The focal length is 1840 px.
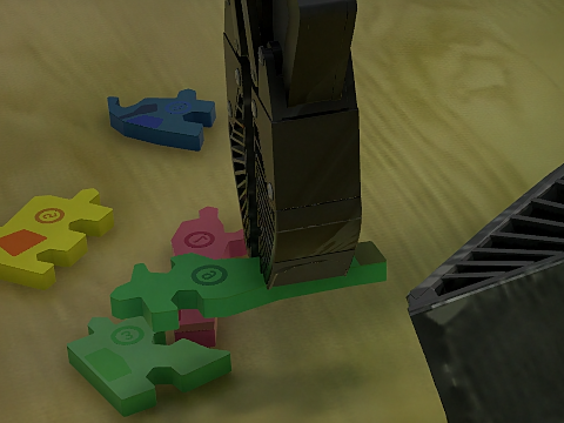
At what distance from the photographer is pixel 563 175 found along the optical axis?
0.237 meters

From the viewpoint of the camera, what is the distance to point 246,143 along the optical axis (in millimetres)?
551

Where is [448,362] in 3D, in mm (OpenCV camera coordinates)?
(20, 19, 226)

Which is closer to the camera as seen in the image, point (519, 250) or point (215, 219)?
point (519, 250)

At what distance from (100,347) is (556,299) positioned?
39.7cm

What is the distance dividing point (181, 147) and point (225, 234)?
8.2 cm

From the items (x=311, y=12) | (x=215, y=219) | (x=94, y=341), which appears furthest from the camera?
(x=215, y=219)

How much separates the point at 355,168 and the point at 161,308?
0.074 meters

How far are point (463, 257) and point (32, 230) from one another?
0.461 m

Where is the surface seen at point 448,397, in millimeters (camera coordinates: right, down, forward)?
(21, 23, 229)

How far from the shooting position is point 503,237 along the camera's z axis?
230 millimetres

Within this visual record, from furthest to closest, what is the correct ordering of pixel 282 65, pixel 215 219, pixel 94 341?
pixel 215 219 → pixel 94 341 → pixel 282 65

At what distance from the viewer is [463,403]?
0.754 feet

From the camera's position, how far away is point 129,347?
60.7 cm

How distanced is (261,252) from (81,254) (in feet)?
0.442

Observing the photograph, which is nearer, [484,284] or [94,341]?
[484,284]

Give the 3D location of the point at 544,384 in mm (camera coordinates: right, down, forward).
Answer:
(33, 22, 230)

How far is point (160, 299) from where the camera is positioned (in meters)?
0.550

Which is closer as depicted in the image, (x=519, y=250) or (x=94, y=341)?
(x=519, y=250)

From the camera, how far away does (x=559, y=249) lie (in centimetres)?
22.5

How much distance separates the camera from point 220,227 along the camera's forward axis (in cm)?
67.0

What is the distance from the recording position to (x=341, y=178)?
0.522m

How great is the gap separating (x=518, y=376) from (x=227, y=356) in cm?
37.6
